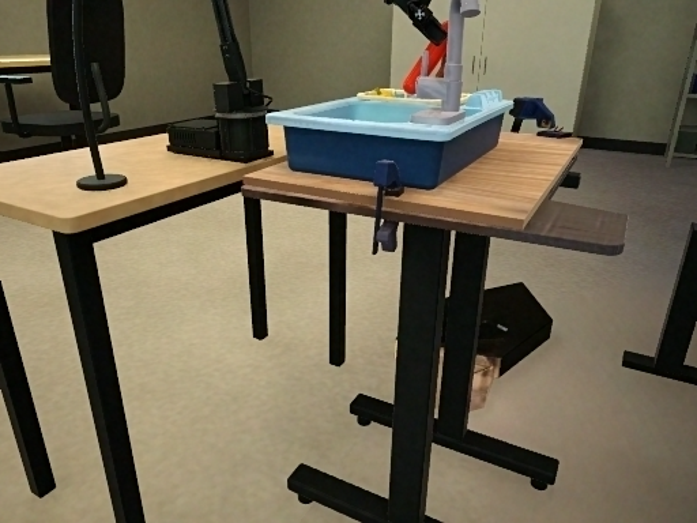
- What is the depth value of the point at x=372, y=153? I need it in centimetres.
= 70.5
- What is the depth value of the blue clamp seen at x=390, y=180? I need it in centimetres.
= 64.5
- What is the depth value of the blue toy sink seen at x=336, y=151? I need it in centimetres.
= 73.0
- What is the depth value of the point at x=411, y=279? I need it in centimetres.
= 78.1
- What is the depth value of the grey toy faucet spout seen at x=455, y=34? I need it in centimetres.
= 66.8
